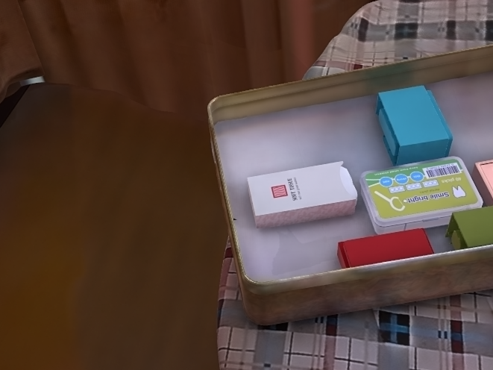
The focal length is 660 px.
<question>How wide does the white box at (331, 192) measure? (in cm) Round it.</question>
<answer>4</answer>
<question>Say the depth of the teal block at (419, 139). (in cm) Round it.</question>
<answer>53</answer>
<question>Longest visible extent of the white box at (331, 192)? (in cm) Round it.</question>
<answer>8</answer>
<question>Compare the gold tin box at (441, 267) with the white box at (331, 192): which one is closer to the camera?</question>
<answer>gold tin box</answer>
